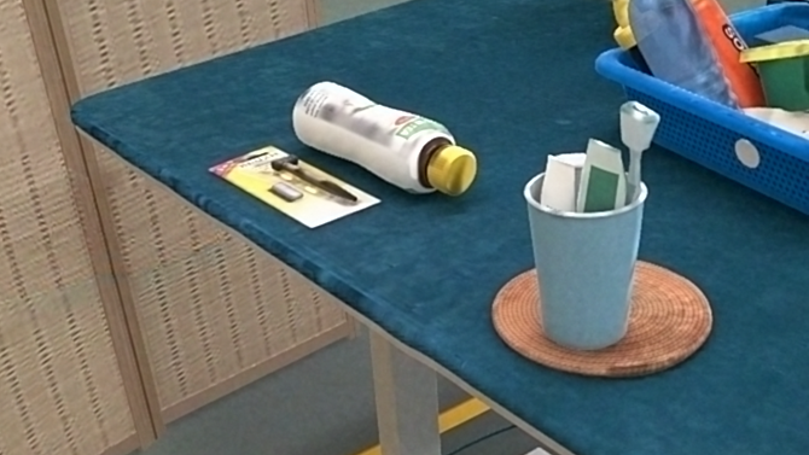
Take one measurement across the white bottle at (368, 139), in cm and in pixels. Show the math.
Physical size ~ 5.7 cm
Edges: (359, 163), (382, 107)
Apparent size = sqrt((382 - 359)**2 + (163 - 107)**2) = 61 px
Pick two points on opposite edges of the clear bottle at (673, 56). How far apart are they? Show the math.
Physical size ~ 5.5 cm
Edges: (651, 68), (709, 39)
Apparent size = sqrt((709 - 651)**2 + (68 - 39)**2) = 65 px
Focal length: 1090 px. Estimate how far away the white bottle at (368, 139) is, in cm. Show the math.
Distance from the camera = focal length * physical size / apparent size = 1090 * 5.7 / 61 = 101.9 cm
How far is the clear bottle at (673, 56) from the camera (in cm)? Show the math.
Distance from the camera = focal length * physical size / apparent size = 1090 * 5.5 / 65 = 92.2 cm
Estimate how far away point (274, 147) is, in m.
1.13
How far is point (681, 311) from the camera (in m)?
0.78
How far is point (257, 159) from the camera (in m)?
1.10
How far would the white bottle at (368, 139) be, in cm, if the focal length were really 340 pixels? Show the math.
Distance from the camera = focal length * physical size / apparent size = 340 * 5.7 / 61 = 31.8 cm
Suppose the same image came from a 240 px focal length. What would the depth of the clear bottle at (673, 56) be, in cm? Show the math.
Distance from the camera = focal length * physical size / apparent size = 240 * 5.5 / 65 = 20.3 cm
